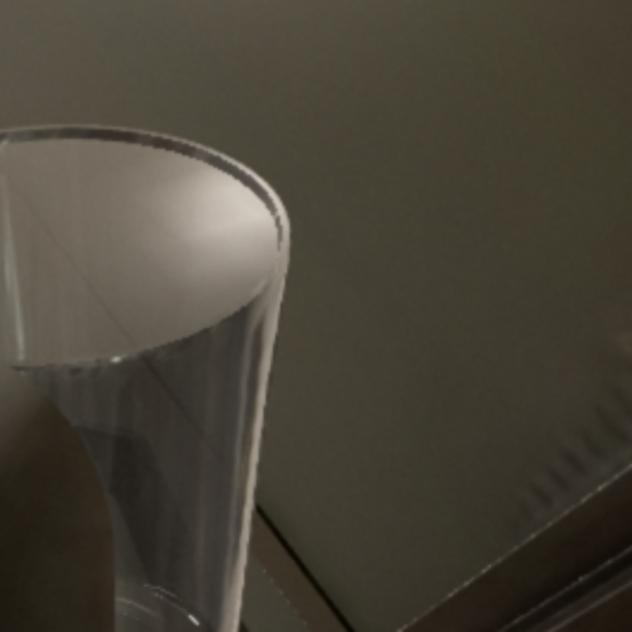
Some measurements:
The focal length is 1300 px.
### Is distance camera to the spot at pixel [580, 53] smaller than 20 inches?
no

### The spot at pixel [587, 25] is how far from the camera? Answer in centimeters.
I'd say 66 centimeters.

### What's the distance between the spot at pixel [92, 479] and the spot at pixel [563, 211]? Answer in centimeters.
The distance is about 71 centimeters.

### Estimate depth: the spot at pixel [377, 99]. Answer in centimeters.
78 centimeters from the camera.

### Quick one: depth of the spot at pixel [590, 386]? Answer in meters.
About 0.77 meters from the camera.

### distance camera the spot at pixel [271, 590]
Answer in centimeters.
Its depth is about 110 centimeters.

